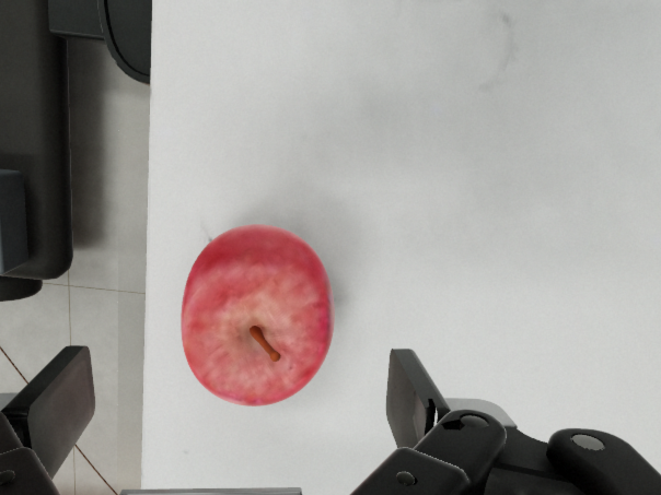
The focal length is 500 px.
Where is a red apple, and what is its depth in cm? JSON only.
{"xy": [268, 289], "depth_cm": 18.6}
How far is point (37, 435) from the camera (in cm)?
10.9
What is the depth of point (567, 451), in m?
0.088
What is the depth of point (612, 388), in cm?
27.3
